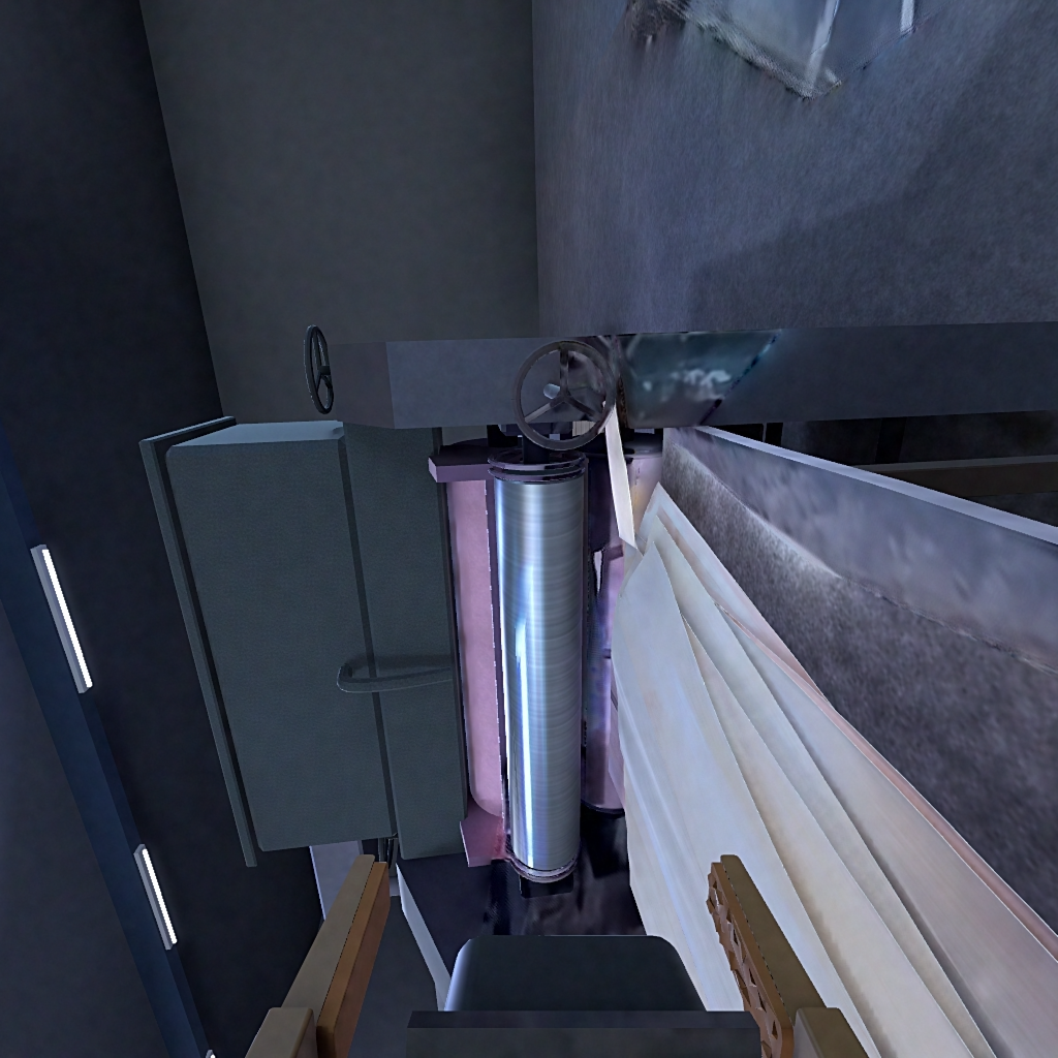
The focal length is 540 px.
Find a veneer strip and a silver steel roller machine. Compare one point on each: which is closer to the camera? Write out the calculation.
Veneer strip: at (627, 522), depth ~ 101.2 cm
Silver steel roller machine: at (540, 831), depth ~ 140.8 cm
Compare the depths: 101.2 < 140.8
Answer: veneer strip
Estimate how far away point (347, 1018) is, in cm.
9.5
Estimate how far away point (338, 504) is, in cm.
129.7
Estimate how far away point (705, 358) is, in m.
0.929
